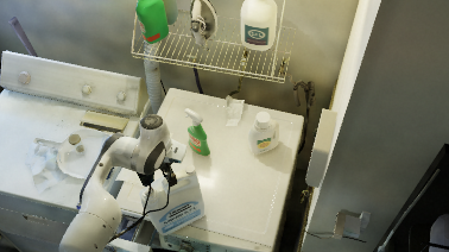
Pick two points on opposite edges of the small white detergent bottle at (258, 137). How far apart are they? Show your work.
True size ≈ 13.7 cm
Edge pixels: (248, 140), (278, 132)
Size in pixels = √((278 - 248)² + (140 - 132)²) = 31 px
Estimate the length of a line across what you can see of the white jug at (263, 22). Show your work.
True size ≈ 15.0 cm
Edge pixels: (241, 22), (276, 22)
Size in pixels = 276 - 241 = 35 px
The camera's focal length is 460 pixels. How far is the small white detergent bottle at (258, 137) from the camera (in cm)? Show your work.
Distance = focal length × true size / size in pixels = 460 × 13.7 / 31 = 203.3 cm
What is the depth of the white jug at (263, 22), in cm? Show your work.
Distance = focal length × true size / size in pixels = 460 × 15.0 / 35 = 197.1 cm
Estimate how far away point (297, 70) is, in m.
2.368
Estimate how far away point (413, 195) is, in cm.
121.8
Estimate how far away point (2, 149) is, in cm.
213.0
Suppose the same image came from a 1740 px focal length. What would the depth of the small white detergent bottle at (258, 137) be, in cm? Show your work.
Distance = focal length × true size / size in pixels = 1740 × 13.7 / 31 = 769.0 cm
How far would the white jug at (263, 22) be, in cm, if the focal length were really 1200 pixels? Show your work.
Distance = focal length × true size / size in pixels = 1200 × 15.0 / 35 = 514.3 cm
